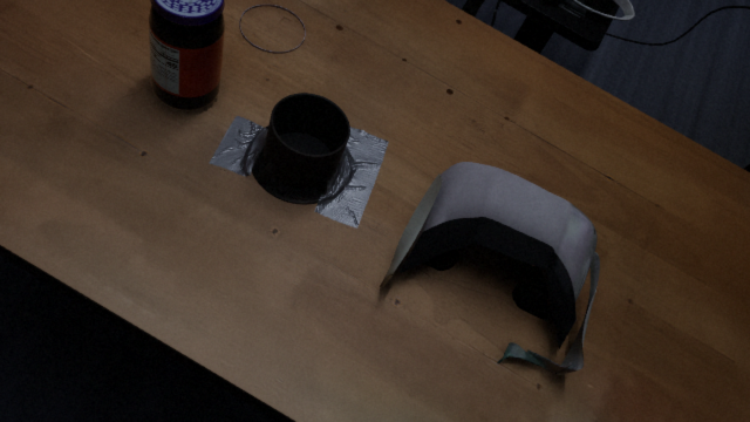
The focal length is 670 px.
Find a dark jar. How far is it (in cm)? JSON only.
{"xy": [177, 52], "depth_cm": 62.8}
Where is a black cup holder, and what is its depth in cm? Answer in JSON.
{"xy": [328, 170], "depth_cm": 67.0}
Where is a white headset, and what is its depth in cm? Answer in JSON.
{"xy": [500, 216], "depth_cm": 64.3}
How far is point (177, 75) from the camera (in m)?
0.654
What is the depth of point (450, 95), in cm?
82.1
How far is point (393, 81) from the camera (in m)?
0.808
